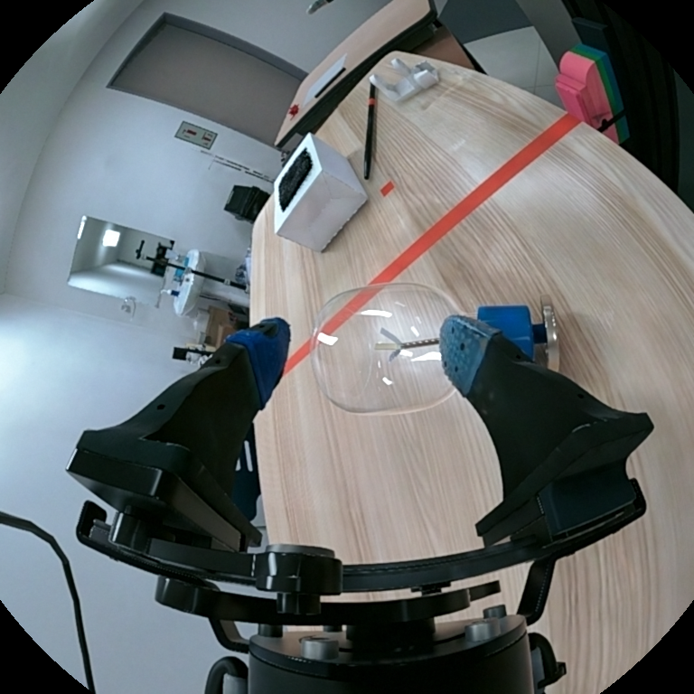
The straight-line distance between the gripper tips and the black fur cloth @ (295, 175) is 33 cm.
Taken left-right from the claw, the white holder stand @ (416, 79) is located 10 cm to the right.
Horizontally, the white box @ (337, 203) is offset from the gripper to the left.
